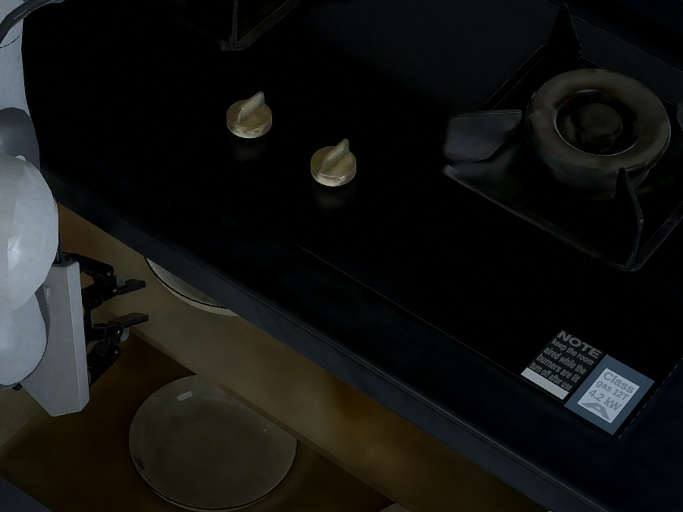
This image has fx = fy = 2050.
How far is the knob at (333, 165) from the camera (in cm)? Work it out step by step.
True size ~ 4.1 cm
Edges: (311, 175), (354, 157)
Size in pixels = sqrt((354 - 311)**2 + (175 - 157)**2) = 47 px
Depth = focal length * true size / size in pixels = 2050 * 4.1 / 47 = 178.8 cm
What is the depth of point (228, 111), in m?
1.837
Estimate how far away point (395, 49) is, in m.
1.939
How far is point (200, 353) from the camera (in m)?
2.035
